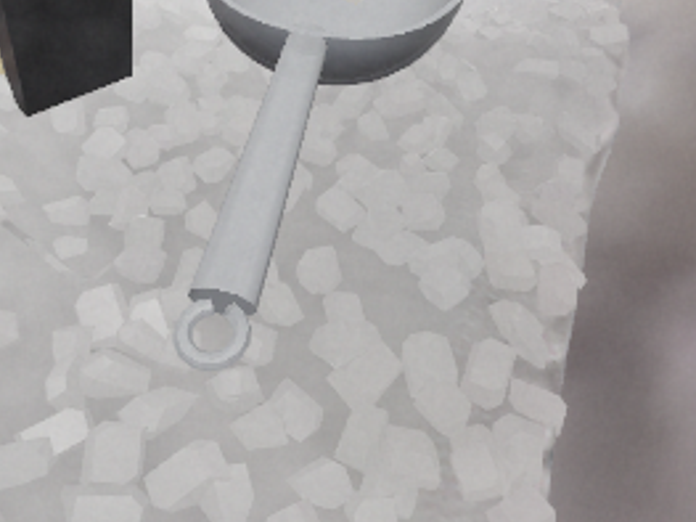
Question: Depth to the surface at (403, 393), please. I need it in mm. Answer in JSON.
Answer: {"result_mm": 132}

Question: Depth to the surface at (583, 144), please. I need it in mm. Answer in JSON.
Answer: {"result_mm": 178}

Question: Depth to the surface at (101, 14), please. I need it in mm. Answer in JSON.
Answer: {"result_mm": 75}

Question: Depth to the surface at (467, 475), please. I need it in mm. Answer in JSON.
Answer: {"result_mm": 121}

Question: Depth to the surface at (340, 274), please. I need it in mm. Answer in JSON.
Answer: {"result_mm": 147}

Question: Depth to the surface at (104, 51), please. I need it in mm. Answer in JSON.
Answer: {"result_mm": 81}

